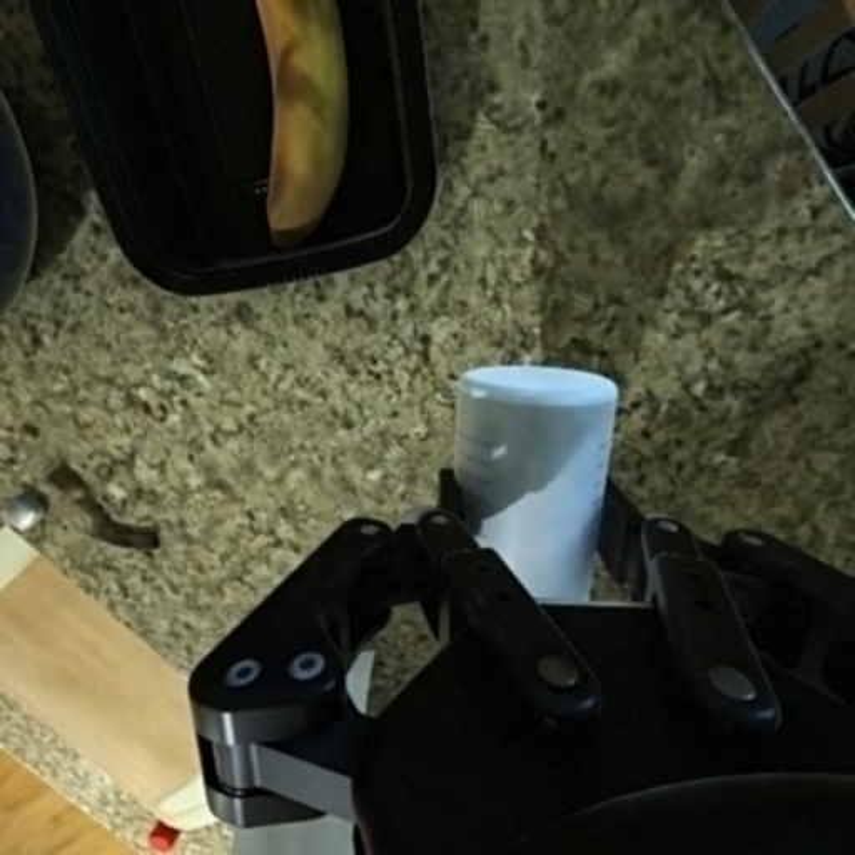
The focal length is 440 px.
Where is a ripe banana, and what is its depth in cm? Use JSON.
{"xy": [323, 82], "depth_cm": 18.3}
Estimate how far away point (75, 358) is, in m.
0.265
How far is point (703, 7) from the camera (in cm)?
18.5
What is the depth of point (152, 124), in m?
0.212
